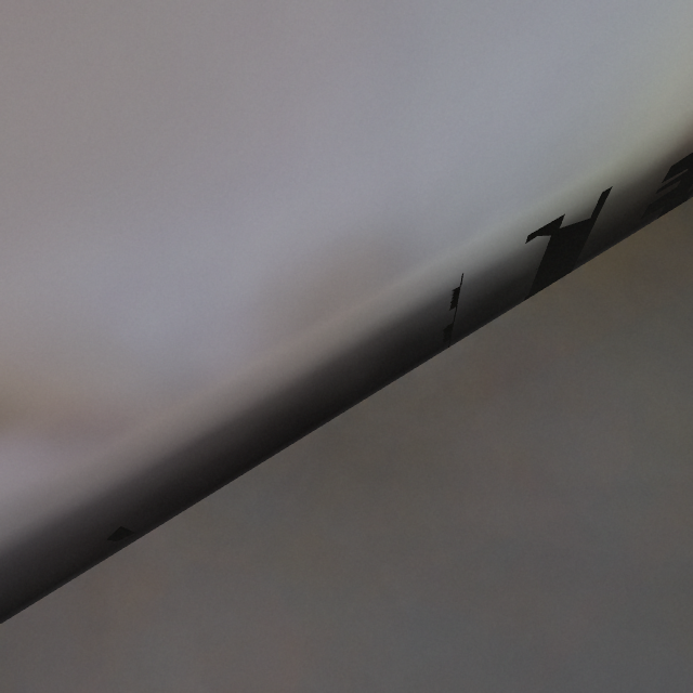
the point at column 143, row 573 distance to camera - 214 mm
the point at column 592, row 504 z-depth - 215 mm
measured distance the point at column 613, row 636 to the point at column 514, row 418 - 91 mm
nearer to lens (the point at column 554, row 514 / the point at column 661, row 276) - the point at column 554, row 514
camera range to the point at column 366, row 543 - 214 mm
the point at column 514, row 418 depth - 237 mm
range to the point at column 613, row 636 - 190 mm
